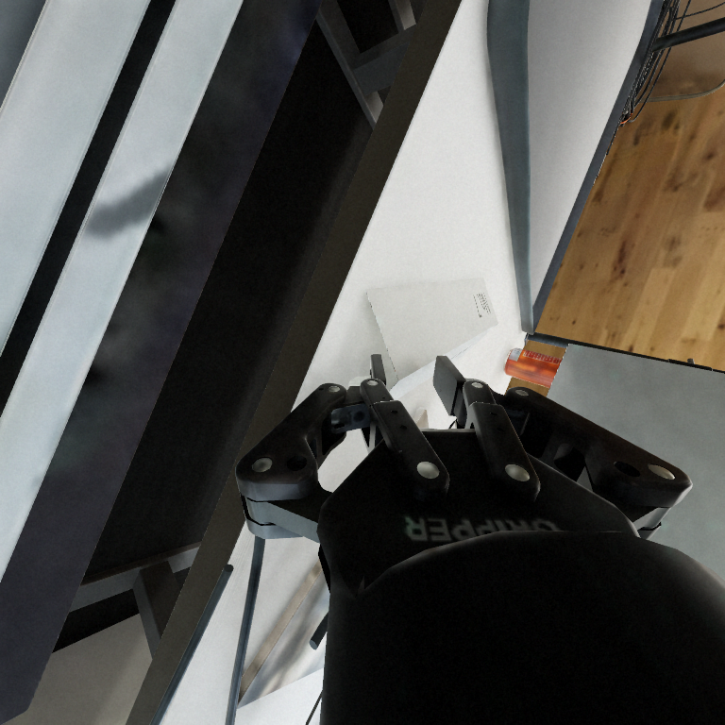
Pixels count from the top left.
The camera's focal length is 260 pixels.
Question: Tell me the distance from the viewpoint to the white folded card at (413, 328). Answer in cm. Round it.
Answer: 17 cm.

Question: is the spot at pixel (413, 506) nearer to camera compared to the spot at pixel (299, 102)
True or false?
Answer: True.

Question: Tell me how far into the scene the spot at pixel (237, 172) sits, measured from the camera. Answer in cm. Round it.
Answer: 34 cm.

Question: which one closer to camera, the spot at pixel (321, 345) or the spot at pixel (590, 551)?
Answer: The spot at pixel (590, 551).

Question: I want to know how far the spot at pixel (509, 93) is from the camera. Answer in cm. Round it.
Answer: 18 cm.

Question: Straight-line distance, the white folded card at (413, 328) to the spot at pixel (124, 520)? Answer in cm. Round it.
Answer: 107 cm.

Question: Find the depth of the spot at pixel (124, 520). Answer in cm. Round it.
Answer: 76 cm.

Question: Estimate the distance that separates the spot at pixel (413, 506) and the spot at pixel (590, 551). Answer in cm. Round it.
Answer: 4 cm.

